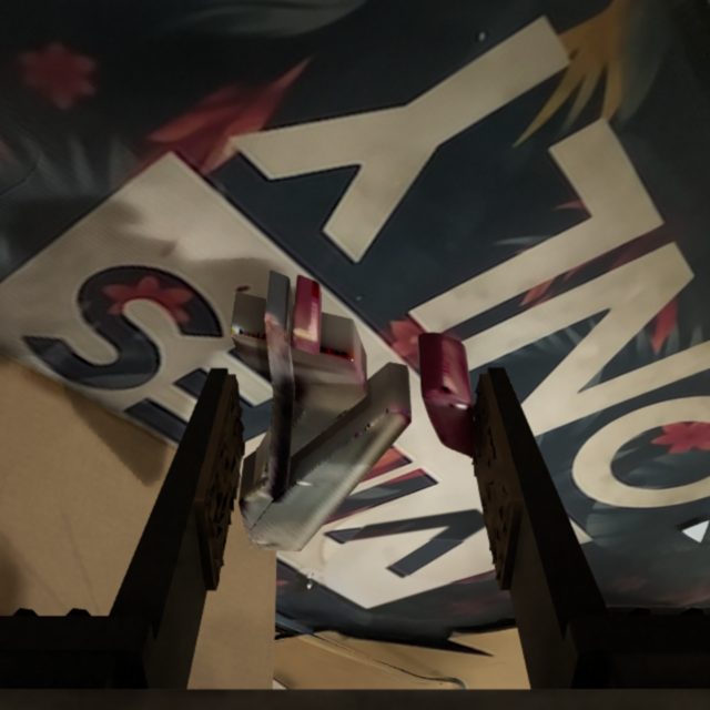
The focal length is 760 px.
**Is it the case that the surface at (155, 33) is closer to the camera than the surface at (416, 199)? Return a boolean.**
True

**Check whether the distance from the camera to the surface at (302, 640) exceeds 90 centimeters. Return a boolean.**
False

**I want to know how far the surface at (452, 77) is from the camera.**
About 16.0 centimeters

**Estimate how far from the lens the surface at (676, 153) is.**
About 17.5 centimeters

**Which is nearer in depth, the surface at (135, 709) or the surface at (316, 216)?**
The surface at (135, 709)

**What's the as-the-crow-flies distance from the surface at (135, 709) to the surface at (316, 216)?**
About 12.2 centimeters

